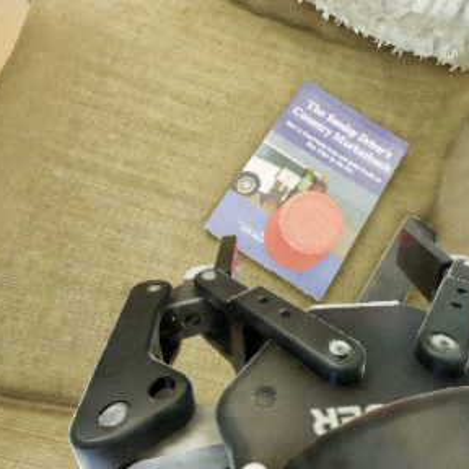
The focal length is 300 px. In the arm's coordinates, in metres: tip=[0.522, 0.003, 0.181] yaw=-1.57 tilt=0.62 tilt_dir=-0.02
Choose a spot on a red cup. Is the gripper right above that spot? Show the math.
Red cup: pixel (302, 214)
Where the gripper would land: (286, 268)
Error right in the picture ~ 0.008 m
Error up in the picture ~ 0.039 m
Picture right, in the arm's axes = (cos(yaw), sin(yaw)) = (cos(-1.57), sin(-1.57)) = (0.001, -1.000)
Picture up, in the arm's axes = (-sin(yaw), cos(yaw)) = (1.000, 0.001)
Move = error right * picture right + error up * picture up = 0.008 * (0.001, -1.000) + 0.039 * (1.000, 0.001) = (0.039, -0.008) m
New position = tip + move = (0.522, 0.003) + (0.039, -0.008) = (0.561, -0.005) m
Length of the move = sqrt(0.039**2 + (-0.008)**2) = 0.040 m
Lined up (within 0.02 m)? 0.040 >= 0.02, so no
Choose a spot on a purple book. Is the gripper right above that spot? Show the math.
Purple book: pixel (305, 142)
Where the gripper would land: (286, 268)
Error right in the picture ~ 0.030 m
Error up in the picture ~ 0.151 m
Picture right, in the arm's axes = (cos(yaw), sin(yaw)) = (cos(-1.57), sin(-1.57)) = (0.001, -1.000)
Picture up, in the arm's axes = (-sin(yaw), cos(yaw)) = (1.000, 0.001)
Move = error right * picture right + error up * picture up = 0.030 * (0.001, -1.000) + 0.151 * (1.000, 0.001) = (0.151, -0.030) m
New position = tip + move = (0.522, 0.003) + (0.151, -0.030) = (0.673, -0.027) m
Length of the move = sqrt(0.151**2 + (-0.030)**2) = 0.154 m
Lined up (within 0.02 m)? 0.154 >= 0.02, so no
